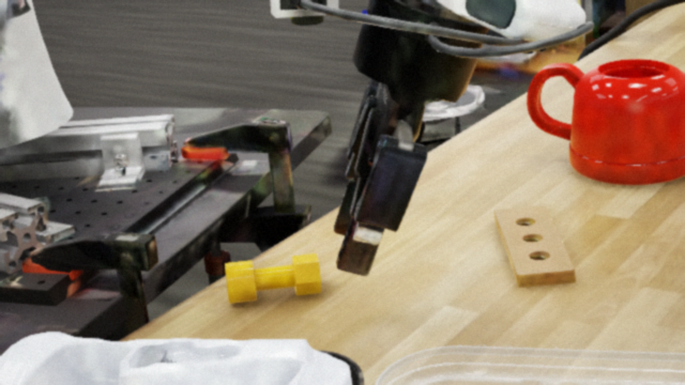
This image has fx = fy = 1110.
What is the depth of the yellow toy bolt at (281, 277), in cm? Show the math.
True span ≈ 6.6 cm
Opposite edges: (226, 283), (320, 273)
Span in pixels = √((320 − 226)² + (283 − 273)²) = 95 px
Distance from the camera = focal length × true span / span in pixels = 1110 × 6.6 / 95 = 77.1 cm
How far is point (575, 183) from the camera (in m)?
0.94
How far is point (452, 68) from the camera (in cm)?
65.5
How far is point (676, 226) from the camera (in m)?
0.84
